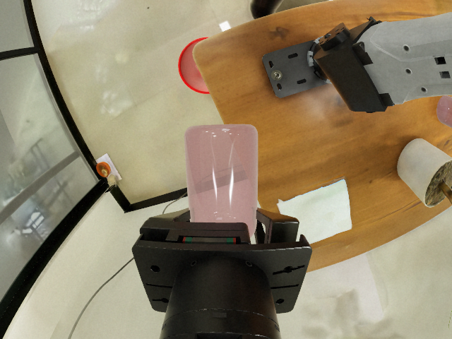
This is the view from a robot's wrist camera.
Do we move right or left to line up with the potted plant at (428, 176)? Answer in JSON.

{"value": "right"}

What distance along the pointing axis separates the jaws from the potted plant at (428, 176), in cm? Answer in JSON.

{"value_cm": 3.0}

